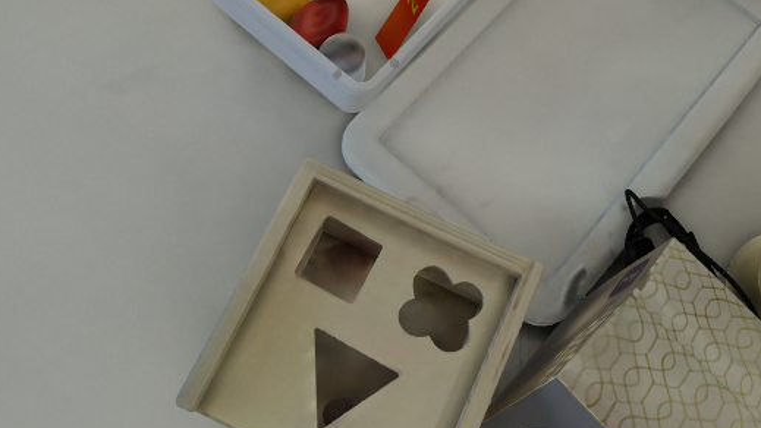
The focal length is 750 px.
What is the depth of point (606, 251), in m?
0.528
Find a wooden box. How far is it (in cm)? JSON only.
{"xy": [392, 321], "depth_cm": 38.6}
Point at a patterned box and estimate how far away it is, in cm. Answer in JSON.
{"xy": [700, 367], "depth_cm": 39.6}
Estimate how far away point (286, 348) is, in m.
0.378
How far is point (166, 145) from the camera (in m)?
0.539
